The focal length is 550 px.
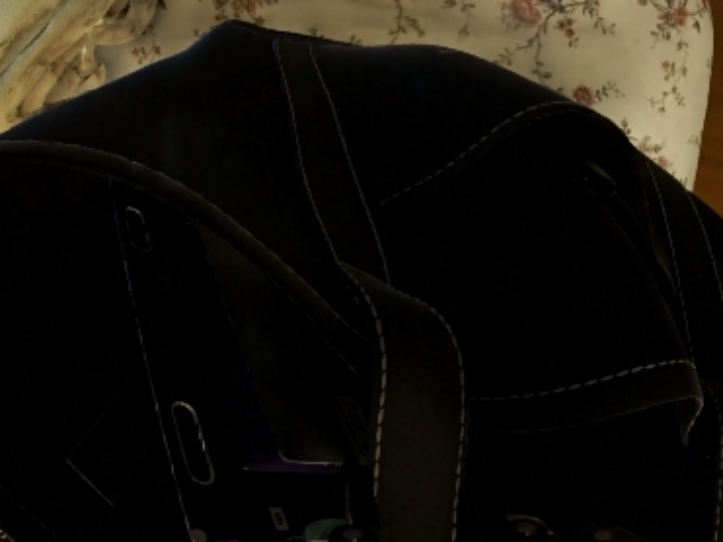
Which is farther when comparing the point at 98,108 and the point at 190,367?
the point at 190,367

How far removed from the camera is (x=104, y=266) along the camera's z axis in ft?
0.804

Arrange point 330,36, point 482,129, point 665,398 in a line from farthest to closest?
point 330,36 > point 482,129 > point 665,398

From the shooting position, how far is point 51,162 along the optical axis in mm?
100

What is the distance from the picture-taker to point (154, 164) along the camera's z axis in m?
0.129

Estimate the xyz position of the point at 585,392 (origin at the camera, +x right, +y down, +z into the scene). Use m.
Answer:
(0.068, 0.034, 0.155)

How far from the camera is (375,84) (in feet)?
0.930

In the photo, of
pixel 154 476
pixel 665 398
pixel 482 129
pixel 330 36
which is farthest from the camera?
pixel 330 36

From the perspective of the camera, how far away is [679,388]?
14.7 centimetres

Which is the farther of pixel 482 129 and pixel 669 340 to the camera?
pixel 482 129

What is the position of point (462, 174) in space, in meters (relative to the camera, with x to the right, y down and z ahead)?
(0.042, -0.041, 0.228)

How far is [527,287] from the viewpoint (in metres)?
0.186

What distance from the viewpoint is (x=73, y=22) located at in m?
0.414

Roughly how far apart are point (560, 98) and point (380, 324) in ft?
0.427

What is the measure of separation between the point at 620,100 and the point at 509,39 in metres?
0.134

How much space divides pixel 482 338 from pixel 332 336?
0.064m

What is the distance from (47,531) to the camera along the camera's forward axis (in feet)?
0.422

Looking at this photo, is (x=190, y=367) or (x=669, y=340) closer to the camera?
(x=669, y=340)

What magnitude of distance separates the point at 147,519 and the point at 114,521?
1.5cm

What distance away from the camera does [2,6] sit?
384mm

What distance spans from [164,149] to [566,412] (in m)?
0.140

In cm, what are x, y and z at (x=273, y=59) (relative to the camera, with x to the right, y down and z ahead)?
(-4.8, -12.7, 31.3)

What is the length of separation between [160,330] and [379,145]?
12.6 cm
